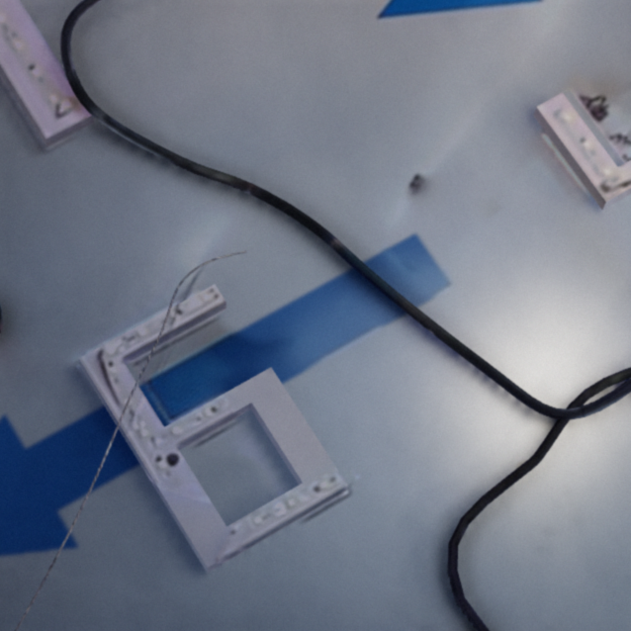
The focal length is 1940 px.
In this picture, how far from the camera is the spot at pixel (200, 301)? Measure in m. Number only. 0.845
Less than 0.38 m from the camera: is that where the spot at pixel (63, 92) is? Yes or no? no
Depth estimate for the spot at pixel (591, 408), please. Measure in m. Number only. 0.841
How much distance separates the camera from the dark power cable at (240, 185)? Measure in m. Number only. 0.871
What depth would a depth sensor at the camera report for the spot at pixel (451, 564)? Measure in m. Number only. 0.811
